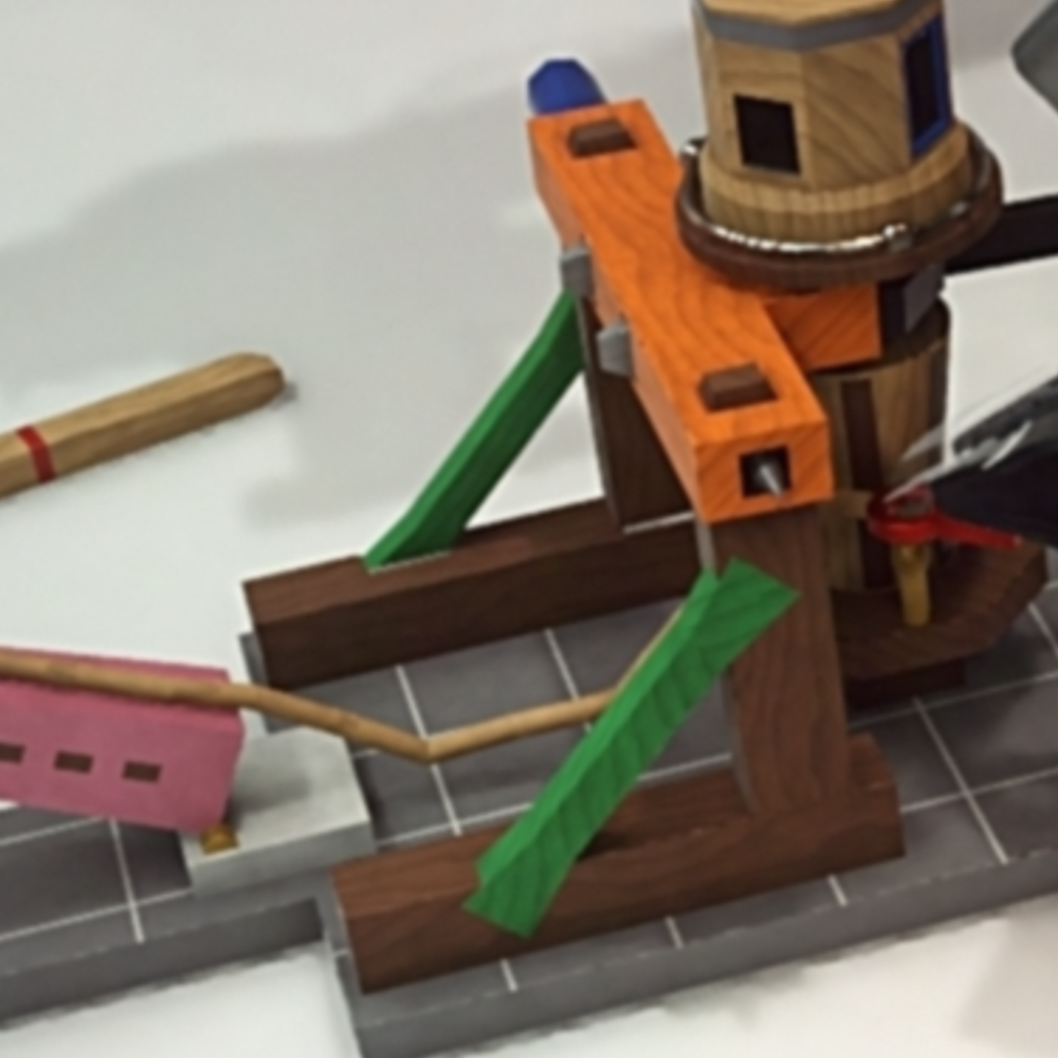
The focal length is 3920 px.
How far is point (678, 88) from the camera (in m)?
1.056
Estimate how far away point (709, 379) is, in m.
0.689
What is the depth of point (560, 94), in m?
0.797
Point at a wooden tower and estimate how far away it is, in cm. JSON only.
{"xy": [782, 145], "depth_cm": 71.8}
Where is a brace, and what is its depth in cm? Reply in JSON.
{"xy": [548, 373], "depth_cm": 80.2}
